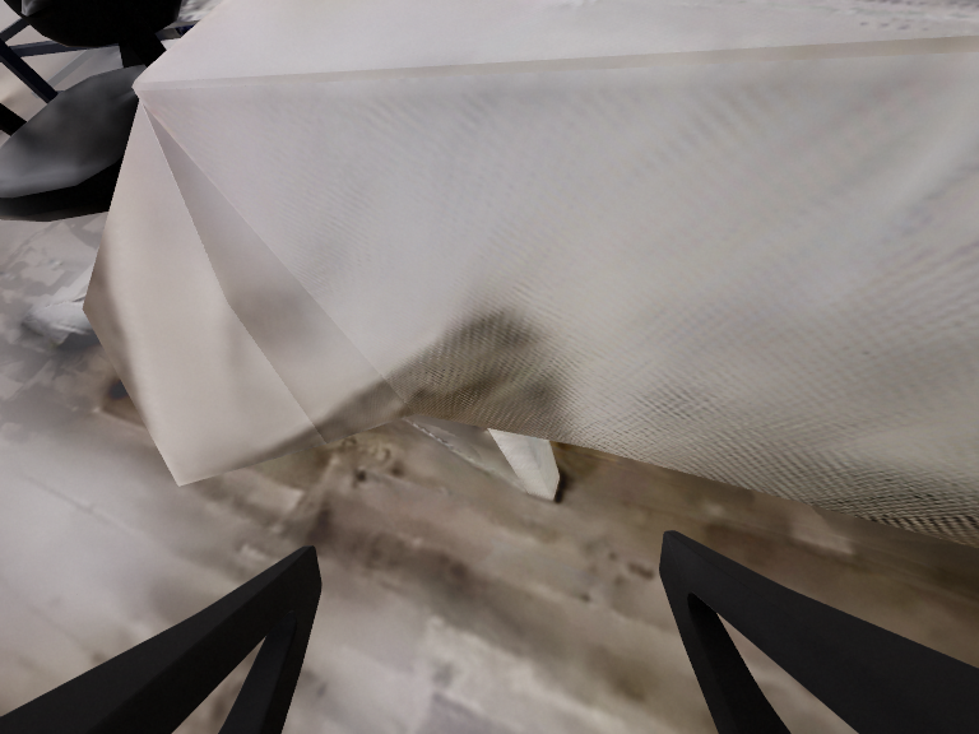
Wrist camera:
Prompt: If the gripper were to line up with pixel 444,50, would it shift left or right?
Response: left

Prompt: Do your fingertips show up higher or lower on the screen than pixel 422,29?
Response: lower

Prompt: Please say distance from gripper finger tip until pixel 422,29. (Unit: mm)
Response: 146

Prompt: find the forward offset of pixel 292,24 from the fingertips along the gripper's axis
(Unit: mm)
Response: 83

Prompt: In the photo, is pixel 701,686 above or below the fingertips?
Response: below

